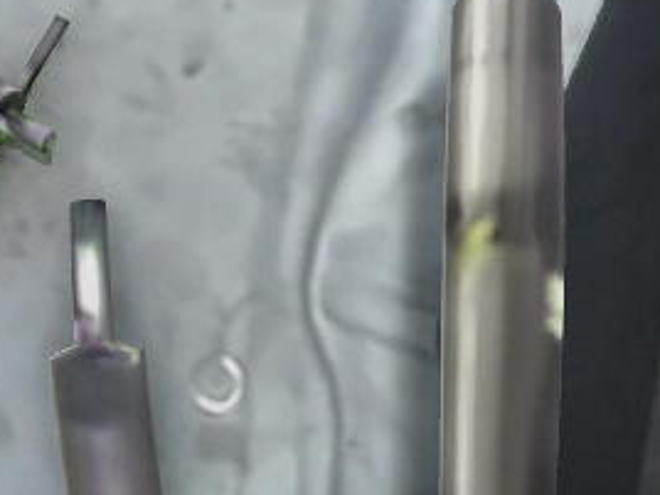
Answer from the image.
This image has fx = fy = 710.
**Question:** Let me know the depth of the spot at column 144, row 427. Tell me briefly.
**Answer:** Looks like 0.124 m.

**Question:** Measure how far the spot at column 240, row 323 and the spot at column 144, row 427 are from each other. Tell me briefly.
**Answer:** Roughly 0.026 m in a straight line.

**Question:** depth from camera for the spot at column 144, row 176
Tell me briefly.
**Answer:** Depth: 0.131 m.

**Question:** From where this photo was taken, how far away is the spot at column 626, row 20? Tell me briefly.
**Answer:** I'd estimate 0.122 m.

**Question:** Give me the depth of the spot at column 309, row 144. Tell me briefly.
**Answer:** About 0.127 m.

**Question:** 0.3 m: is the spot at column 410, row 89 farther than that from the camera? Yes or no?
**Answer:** No

